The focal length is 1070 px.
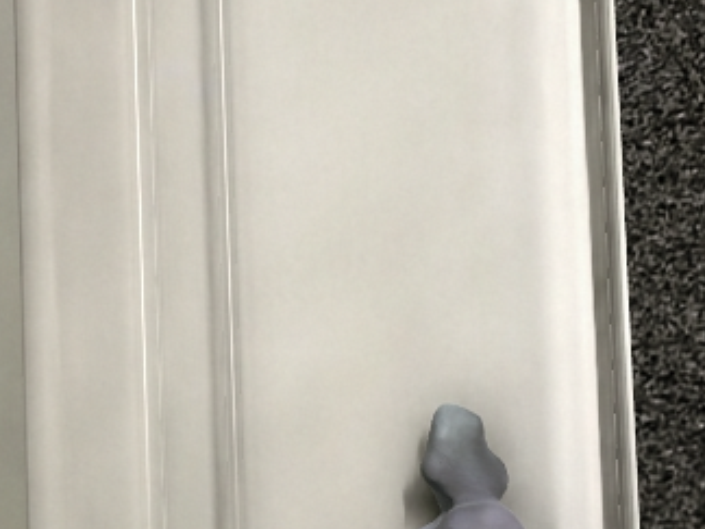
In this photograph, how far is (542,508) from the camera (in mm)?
174

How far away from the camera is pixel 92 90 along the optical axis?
0.179 m

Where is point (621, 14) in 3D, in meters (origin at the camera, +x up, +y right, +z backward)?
(0.194, 0.211, -0.840)

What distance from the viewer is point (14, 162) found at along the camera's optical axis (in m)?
0.633

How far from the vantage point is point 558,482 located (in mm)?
174

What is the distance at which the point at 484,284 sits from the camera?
7.14 inches

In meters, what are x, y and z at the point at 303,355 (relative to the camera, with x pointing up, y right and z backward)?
(-0.017, -0.009, -0.193)

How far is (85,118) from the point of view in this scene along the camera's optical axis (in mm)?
179

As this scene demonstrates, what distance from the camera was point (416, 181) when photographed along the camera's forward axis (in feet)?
0.615

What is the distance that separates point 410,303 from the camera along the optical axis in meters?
0.186

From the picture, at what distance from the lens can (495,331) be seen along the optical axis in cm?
18.0
